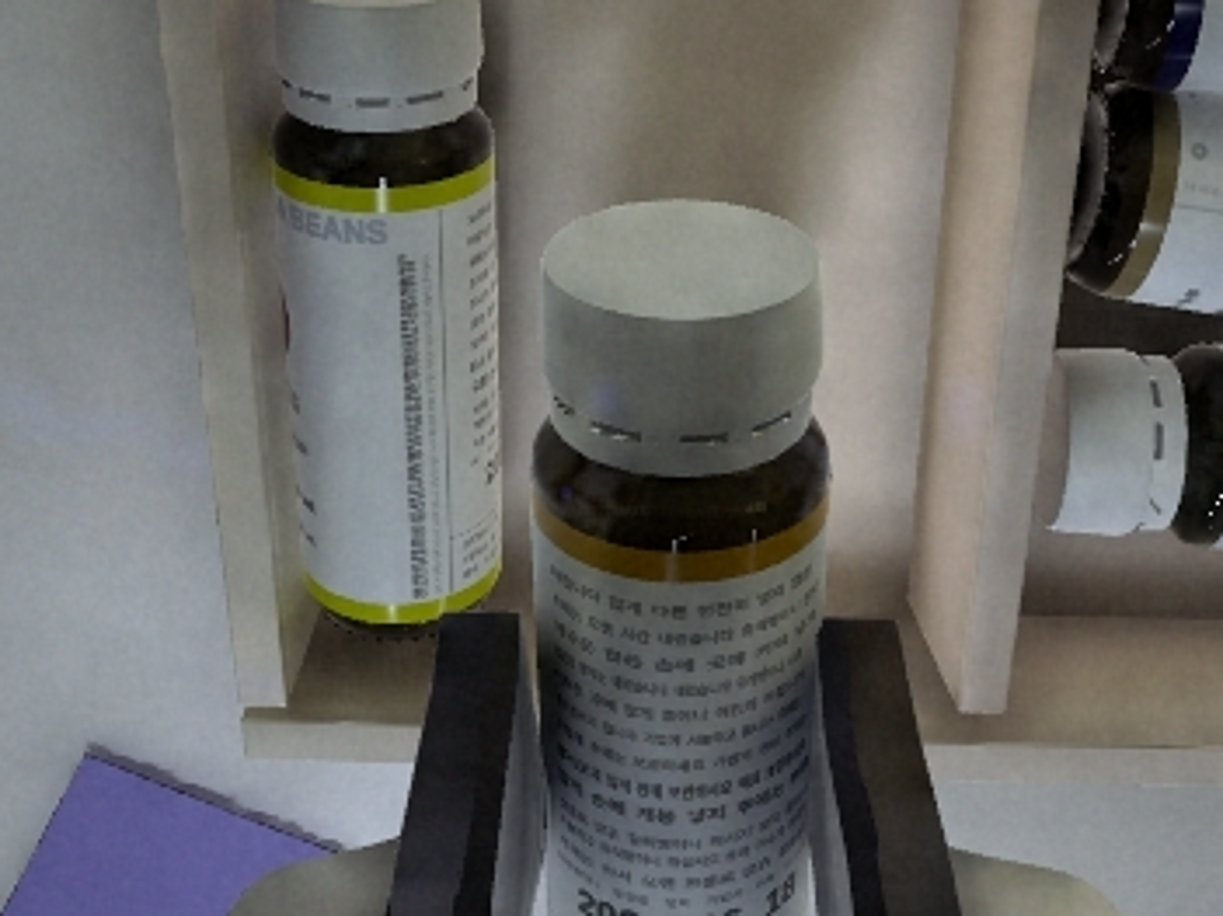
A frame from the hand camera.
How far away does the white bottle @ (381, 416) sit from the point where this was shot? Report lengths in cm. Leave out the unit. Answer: 19.8
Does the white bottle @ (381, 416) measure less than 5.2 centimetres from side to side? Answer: Yes
